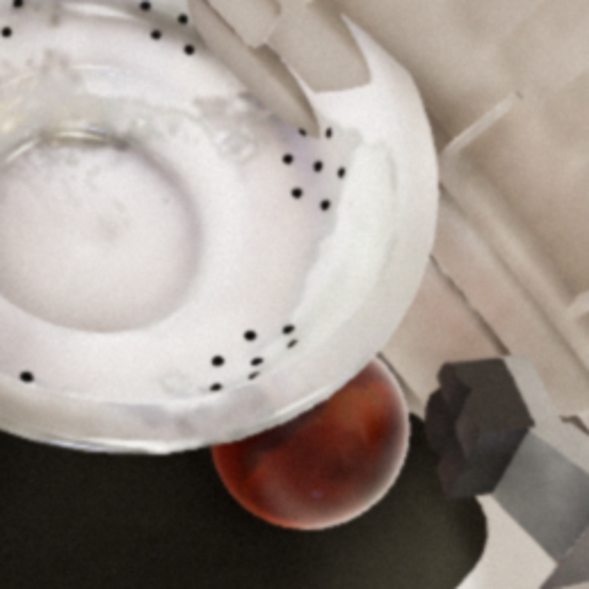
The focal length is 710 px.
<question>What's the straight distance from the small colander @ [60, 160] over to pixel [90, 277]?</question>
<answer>1.1in</answer>
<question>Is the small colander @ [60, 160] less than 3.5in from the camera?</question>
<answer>Nope</answer>
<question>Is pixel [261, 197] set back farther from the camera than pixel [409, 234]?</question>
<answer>Yep</answer>
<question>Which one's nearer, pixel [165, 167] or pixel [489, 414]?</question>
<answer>Pixel [489, 414]</answer>
